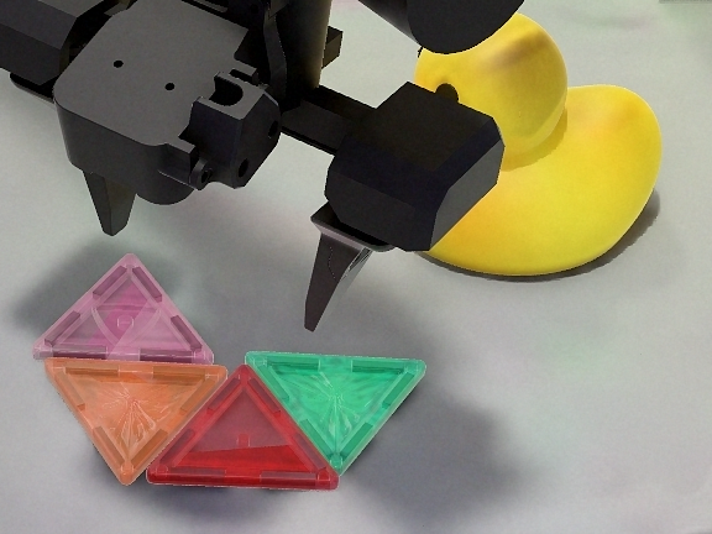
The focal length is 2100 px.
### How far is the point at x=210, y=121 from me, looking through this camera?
It's about 654 mm away.

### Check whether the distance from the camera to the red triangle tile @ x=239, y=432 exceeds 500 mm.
Yes

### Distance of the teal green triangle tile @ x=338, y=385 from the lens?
Its depth is about 831 mm.

